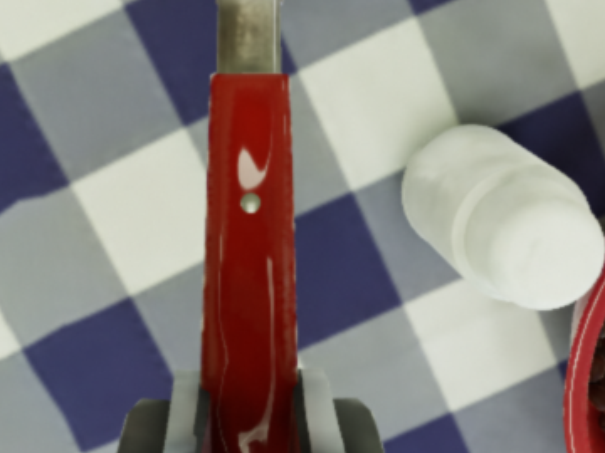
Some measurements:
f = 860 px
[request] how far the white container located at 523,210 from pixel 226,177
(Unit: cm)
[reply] 10.6
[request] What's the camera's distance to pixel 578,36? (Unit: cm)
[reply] 27.9
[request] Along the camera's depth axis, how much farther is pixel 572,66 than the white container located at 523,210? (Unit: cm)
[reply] 6.2
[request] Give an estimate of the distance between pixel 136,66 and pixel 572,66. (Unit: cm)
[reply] 14.0
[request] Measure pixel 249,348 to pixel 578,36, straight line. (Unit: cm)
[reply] 18.6
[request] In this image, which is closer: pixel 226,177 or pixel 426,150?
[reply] pixel 226,177
